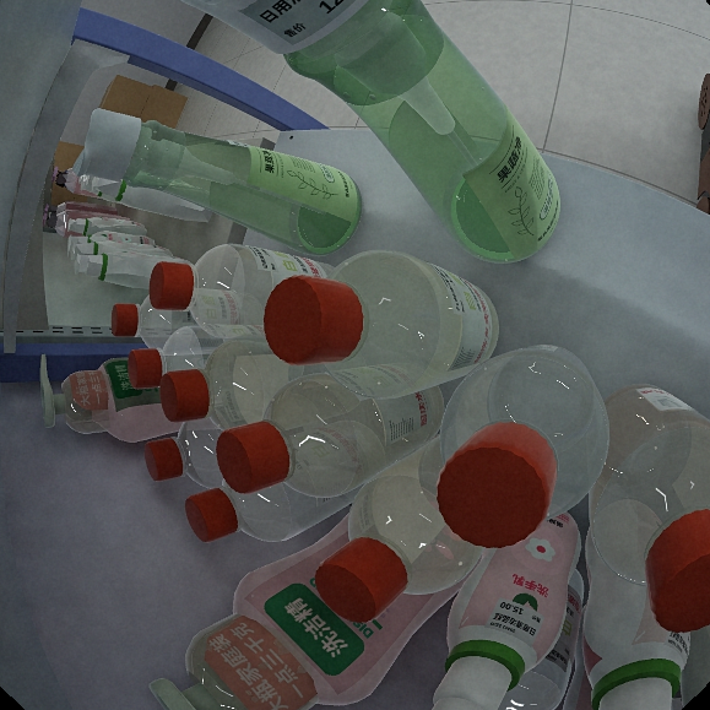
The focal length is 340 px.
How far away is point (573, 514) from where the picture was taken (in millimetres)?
191

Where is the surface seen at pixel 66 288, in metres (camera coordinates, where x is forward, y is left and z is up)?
(0.426, 0.495, 0.109)

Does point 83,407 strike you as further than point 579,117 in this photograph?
No

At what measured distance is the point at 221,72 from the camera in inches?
9.75

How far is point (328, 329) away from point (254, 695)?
0.497 feet

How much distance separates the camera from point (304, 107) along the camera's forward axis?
3.460 ft

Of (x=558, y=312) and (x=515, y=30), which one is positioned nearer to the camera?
(x=558, y=312)

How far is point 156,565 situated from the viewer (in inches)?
6.64

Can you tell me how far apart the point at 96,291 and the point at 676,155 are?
1.228 metres

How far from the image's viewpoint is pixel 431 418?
0.222 meters

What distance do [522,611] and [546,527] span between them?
0.073 m

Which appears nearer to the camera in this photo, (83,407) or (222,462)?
(222,462)

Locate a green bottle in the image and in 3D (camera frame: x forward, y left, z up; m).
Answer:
(383, 69), at (0.067, -0.008, 0.075)

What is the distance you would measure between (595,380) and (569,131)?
748 mm

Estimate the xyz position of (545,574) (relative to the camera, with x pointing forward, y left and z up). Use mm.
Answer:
(126, -94, -110)

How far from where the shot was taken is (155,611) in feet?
0.452

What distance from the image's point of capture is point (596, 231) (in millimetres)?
176

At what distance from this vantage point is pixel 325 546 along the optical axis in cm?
17.9
